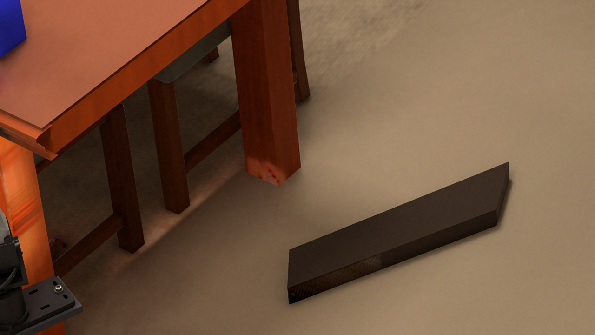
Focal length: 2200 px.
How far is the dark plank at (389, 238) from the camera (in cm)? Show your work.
Physical size ≈ 44.5 cm
Endpoints: (287, 279), (505, 192)
Size in the image = √((505 − 287)² + (279 − 192)²) = 235 px
Depth = focal length × physical size / size in the image = 2200 × 44.5 / 235 = 416.6 cm
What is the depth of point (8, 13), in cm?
335.9
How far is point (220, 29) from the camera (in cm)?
393.8
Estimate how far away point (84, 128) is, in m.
3.328
